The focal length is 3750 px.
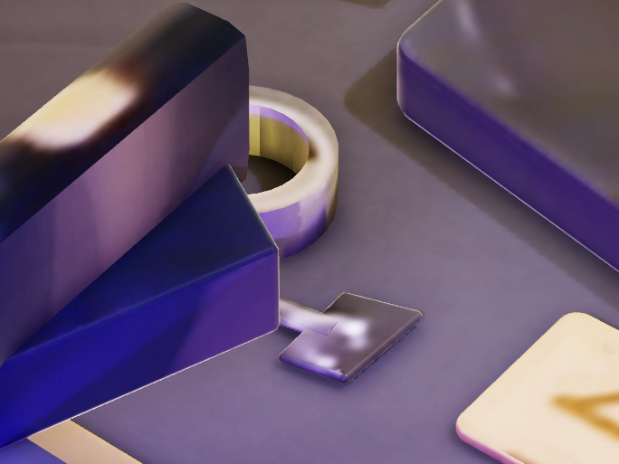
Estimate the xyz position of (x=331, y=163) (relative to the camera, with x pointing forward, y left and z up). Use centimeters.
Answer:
(89.0, -0.5, 1.6)

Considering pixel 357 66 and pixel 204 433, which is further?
pixel 357 66

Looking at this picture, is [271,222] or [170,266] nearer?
[170,266]

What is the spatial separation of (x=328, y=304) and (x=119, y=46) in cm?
15.9

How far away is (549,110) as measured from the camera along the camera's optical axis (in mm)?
898

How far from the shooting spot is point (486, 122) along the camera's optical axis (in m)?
0.899

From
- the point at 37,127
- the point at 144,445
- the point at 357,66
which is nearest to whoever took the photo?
the point at 37,127

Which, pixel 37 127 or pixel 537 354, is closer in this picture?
pixel 37 127

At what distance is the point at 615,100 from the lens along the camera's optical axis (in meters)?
0.901

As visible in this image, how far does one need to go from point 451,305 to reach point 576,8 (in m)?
0.094

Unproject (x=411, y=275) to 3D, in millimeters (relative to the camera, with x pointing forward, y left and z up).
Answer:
(885, -24, -10)

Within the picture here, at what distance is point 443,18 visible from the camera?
0.925 m

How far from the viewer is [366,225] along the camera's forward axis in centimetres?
89.8

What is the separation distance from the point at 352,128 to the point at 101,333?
0.219 meters

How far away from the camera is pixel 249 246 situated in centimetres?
73.1

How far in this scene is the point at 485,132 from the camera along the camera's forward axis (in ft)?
2.955

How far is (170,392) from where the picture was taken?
2.804 ft

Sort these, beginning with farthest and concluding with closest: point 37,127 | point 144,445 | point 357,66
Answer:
point 357,66 > point 144,445 > point 37,127

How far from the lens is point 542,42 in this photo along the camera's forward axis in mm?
918

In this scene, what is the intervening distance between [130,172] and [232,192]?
0.031 m

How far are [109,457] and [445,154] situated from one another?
147 mm

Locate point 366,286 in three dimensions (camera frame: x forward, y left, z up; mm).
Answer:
(882, -13, -13)

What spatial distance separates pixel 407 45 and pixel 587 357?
4.02 inches
